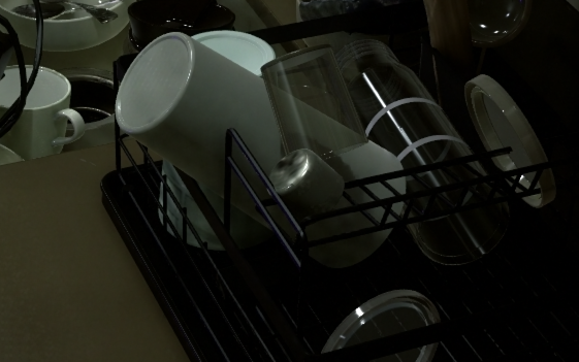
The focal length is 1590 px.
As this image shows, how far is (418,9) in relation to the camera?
1.22 m

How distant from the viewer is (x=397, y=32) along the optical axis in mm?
1349

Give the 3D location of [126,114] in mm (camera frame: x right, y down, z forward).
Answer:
(-100, -40, 977)

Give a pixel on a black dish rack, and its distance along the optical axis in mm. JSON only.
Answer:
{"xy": [502, 331], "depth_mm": 1082}

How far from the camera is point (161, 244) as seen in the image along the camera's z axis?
112.0cm

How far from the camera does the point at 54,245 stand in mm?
1143

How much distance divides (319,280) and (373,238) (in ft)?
0.23

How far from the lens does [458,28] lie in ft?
3.79

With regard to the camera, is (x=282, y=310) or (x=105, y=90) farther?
(x=105, y=90)

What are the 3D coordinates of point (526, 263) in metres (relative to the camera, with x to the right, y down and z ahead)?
(0.170, 0.059, 1.143)

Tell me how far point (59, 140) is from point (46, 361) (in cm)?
51.1

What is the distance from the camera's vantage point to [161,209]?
3.609 feet

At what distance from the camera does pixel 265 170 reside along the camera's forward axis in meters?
0.99

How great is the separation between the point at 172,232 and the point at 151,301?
5.5 cm

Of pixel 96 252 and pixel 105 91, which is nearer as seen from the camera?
pixel 96 252

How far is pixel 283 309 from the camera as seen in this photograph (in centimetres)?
109.1

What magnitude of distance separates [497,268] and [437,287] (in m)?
0.05

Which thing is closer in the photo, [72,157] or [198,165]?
[198,165]

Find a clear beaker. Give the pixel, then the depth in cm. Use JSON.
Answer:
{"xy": [298, 95], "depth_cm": 91.3}
